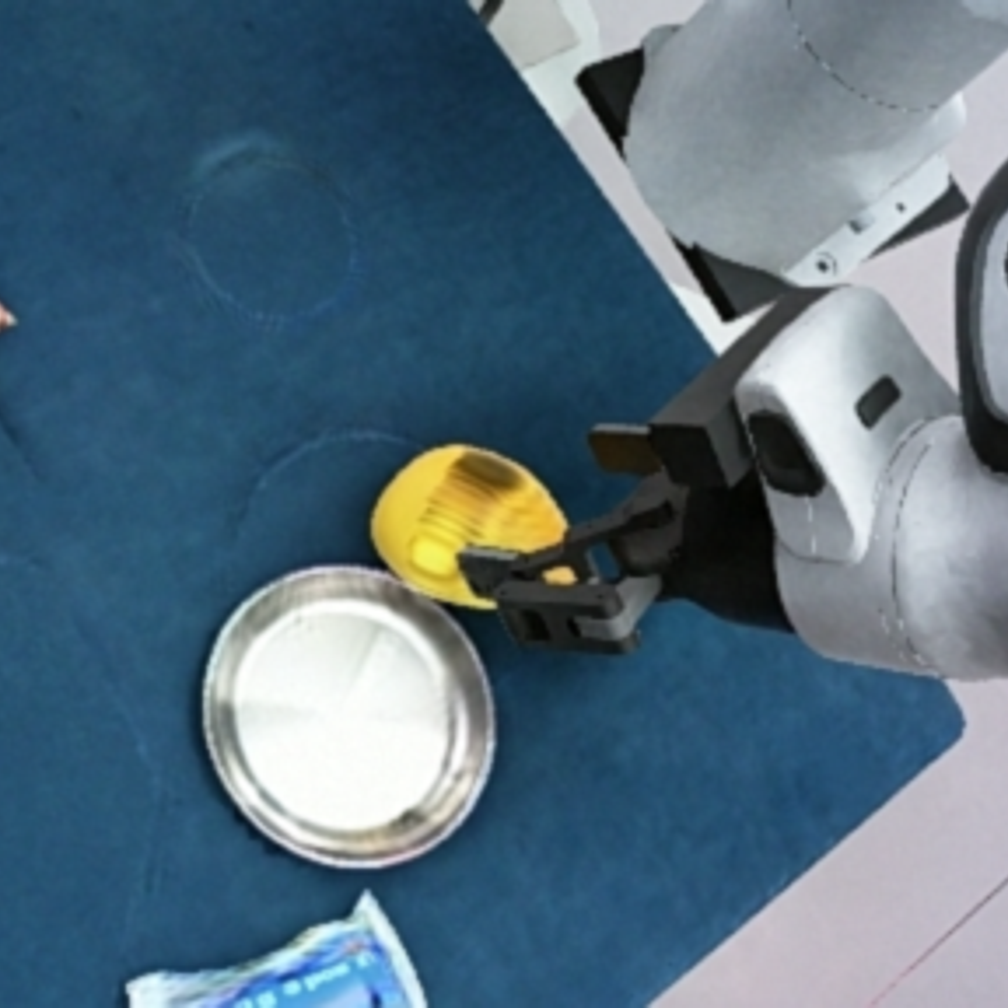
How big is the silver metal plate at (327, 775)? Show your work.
Real size ≈ 14.2 cm
Edge pixels: (240, 605), (458, 824)
Size in the image = √((458 − 240)² + (824 − 605)²) = 309 px
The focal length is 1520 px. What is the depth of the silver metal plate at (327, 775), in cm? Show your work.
Distance from the camera = focal length × real size / size in the image = 1520 × 14.2 / 309 = 69.9 cm
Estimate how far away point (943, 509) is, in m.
0.473
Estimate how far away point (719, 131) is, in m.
0.815
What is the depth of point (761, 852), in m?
0.757
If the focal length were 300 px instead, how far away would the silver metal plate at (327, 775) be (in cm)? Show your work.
Distance from the camera = focal length × real size / size in the image = 300 × 14.2 / 309 = 13.8 cm
